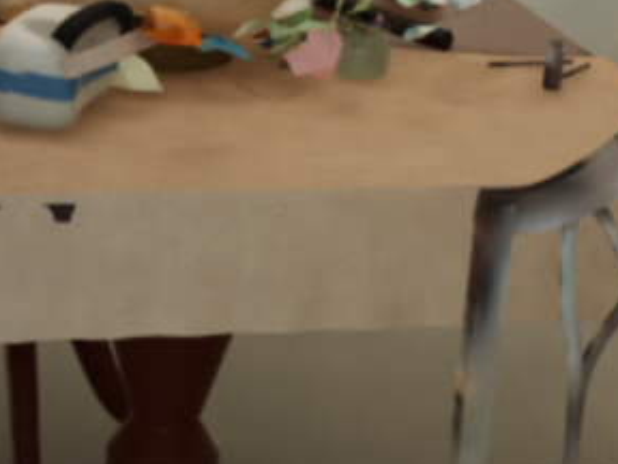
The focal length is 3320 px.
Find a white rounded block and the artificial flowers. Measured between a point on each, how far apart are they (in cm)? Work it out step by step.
White rounded block: pixel (31, 84), depth ≈ 315.7 cm
Artificial flowers: pixel (344, 44), depth ≈ 346.6 cm
Offset in the image plane ≈ 27.0 cm
Depth offset = 346.6 - 315.7 = 30.9 cm
Total distance = √(offset in the image plane² + depth offset²) = √(27.0² + 30.9²) = 41.0 cm
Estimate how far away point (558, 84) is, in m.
3.510
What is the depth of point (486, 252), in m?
2.729
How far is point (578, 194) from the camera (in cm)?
274.2
